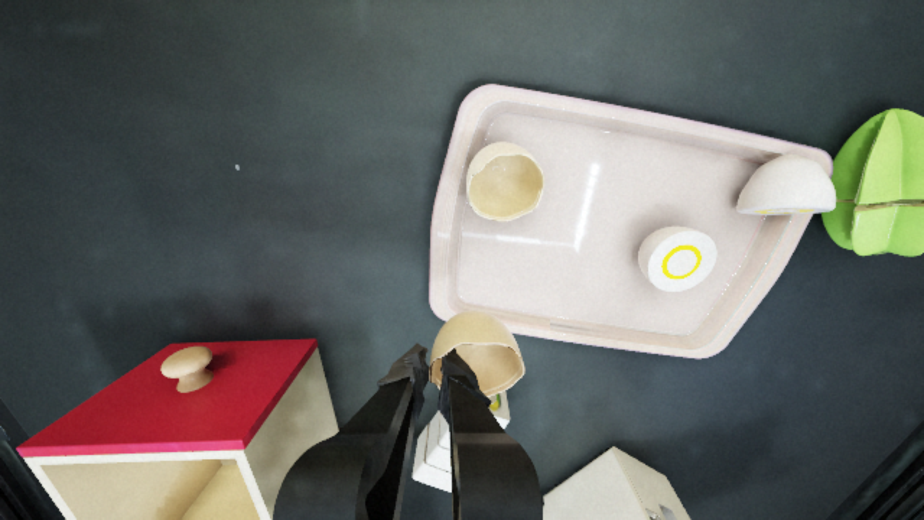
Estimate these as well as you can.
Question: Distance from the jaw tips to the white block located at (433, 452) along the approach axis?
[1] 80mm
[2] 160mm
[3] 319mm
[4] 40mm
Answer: [4]

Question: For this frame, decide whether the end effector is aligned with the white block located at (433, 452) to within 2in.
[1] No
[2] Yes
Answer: [1]

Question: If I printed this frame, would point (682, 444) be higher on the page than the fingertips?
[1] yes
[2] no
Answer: [2]

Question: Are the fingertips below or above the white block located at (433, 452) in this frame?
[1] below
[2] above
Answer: [2]

